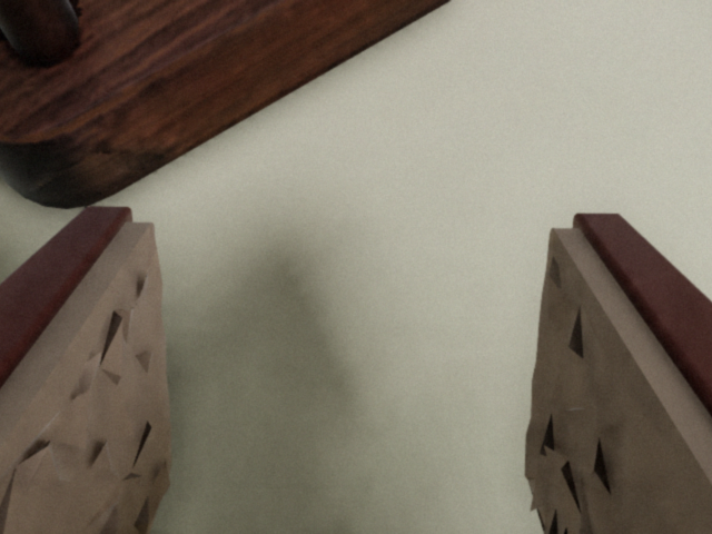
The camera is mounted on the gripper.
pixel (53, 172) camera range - 106 mm
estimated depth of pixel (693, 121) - 120 mm
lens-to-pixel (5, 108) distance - 98 mm
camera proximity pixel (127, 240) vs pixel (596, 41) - pixel (127, 240)
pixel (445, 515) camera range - 103 mm
